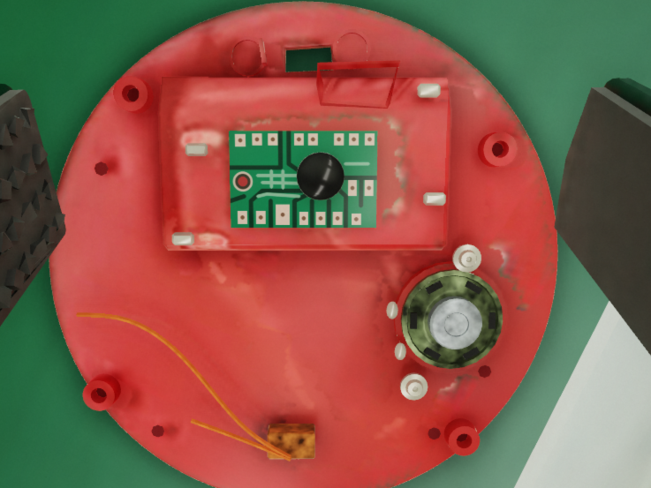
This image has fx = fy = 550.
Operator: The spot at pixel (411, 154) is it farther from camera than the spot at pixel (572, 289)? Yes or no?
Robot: no
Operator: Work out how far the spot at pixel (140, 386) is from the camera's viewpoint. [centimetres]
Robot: 14.0
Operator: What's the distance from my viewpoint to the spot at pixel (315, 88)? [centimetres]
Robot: 12.2
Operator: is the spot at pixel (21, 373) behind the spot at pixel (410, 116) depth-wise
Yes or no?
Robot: yes
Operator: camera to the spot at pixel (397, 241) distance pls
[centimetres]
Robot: 12.3
